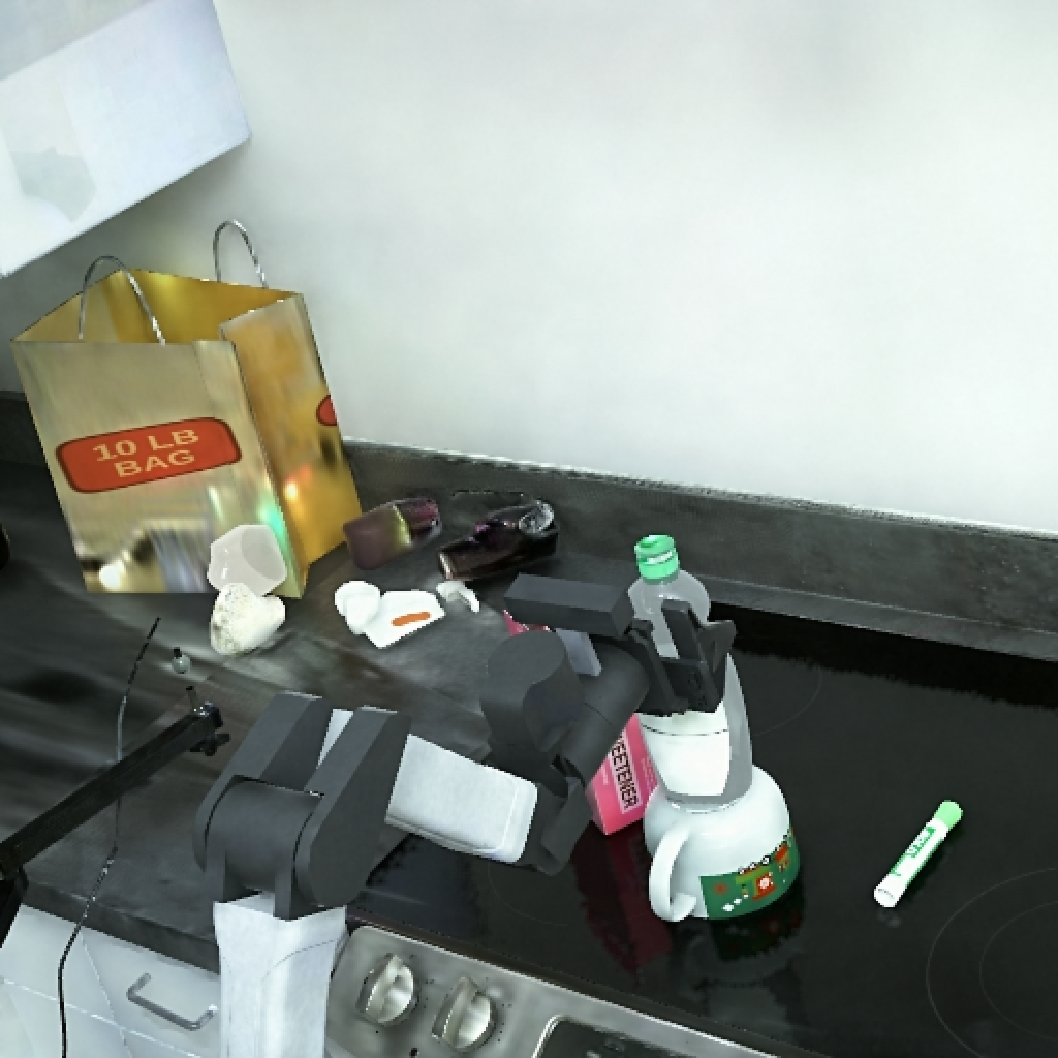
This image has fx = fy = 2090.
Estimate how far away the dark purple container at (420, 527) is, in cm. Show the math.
True span ≈ 10.7 cm
Edge pixels: (349, 551), (437, 511)
Apparent span = sqrt((437 - 349)^2 + (551 - 511)^2) = 97 px
Depth = focal length * true span / apparent span = 2090 * 10.7 / 97 = 230.5 cm
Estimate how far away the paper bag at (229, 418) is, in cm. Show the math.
True span ≈ 32.6 cm
Edge pixels: (49, 470), (328, 391)
Apparent span = sqrt((328 - 49)^2 + (470 - 391)^2) = 290 px
Depth = focal length * true span / apparent span = 2090 * 32.6 / 290 = 234.9 cm
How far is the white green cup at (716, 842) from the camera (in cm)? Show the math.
True span ≈ 9.6 cm
Edge pixels: (708, 803), (732, 916)
Apparent span = sqrt((732 - 708)^2 + (916 - 803)^2) = 116 px
Depth = focal length * true span / apparent span = 2090 * 9.6 / 116 = 173.0 cm
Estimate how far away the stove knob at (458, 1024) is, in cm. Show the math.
True span ≈ 5.3 cm
Edge pixels: (442, 1043), (486, 994)
Apparent span = sqrt((486 - 442)^2 + (1043 - 994)^2) = 66 px
Depth = focal length * true span / apparent span = 2090 * 5.3 / 66 = 167.8 cm
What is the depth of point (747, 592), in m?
2.102
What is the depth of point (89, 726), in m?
2.152
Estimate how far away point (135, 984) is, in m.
1.930
